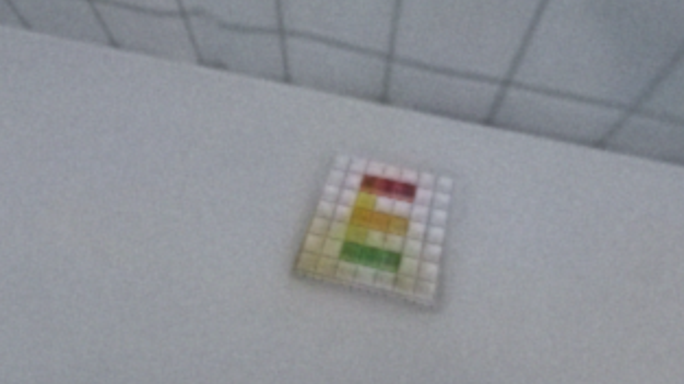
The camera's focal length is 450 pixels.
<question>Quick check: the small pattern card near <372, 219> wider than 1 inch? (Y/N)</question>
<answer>Y</answer>
